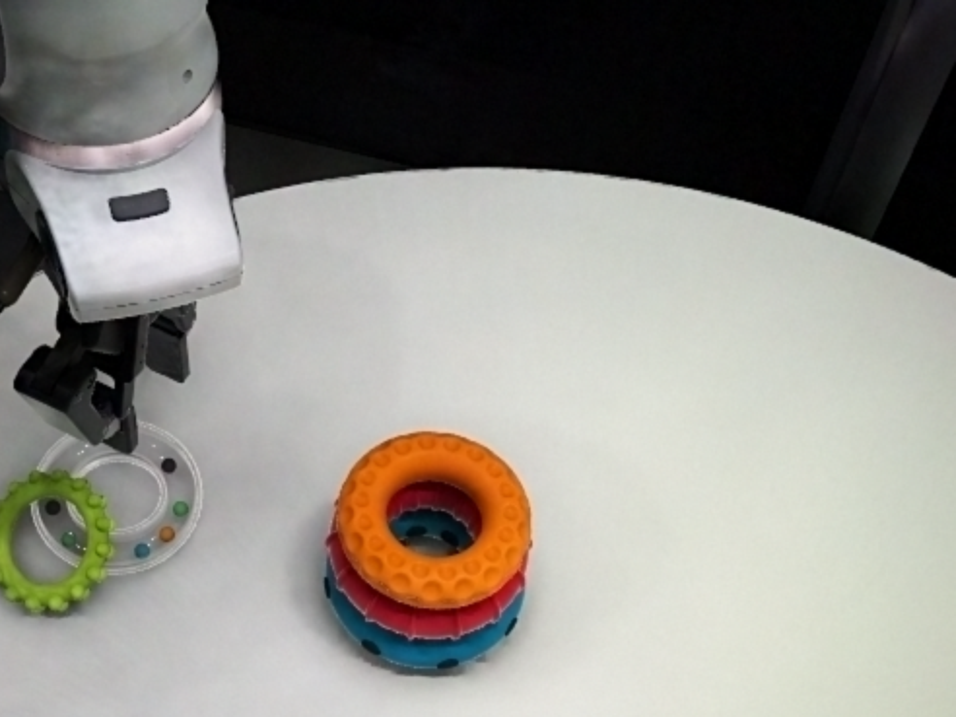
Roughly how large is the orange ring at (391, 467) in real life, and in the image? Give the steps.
True size ~ 8.7 cm
Opposite edges: (336, 519), (530, 519)
Size in pixels = 530 - 336 = 194 px
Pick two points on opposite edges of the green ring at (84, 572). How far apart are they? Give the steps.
True size ~ 6.4 cm
Opposite edges: (23, 602), (75, 478)
Size in pixels = sqrt((75 - 23)**2 + (602 - 478)**2) = 134 px
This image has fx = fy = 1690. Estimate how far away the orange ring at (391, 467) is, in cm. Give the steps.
Distance from the camera = focal length * true size / size in pixels = 1690 * 8.7 / 194 = 75.8 cm
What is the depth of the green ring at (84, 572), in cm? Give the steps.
Distance from the camera = focal length * true size / size in pixels = 1690 * 6.4 / 134 = 80.7 cm
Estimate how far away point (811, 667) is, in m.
0.81
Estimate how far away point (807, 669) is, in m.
0.81
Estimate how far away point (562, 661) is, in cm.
80.9
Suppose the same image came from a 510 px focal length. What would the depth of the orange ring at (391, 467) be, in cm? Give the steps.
Distance from the camera = focal length * true size / size in pixels = 510 * 8.7 / 194 = 22.9 cm
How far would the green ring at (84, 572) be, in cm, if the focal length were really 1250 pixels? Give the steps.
Distance from the camera = focal length * true size / size in pixels = 1250 * 6.4 / 134 = 59.7 cm
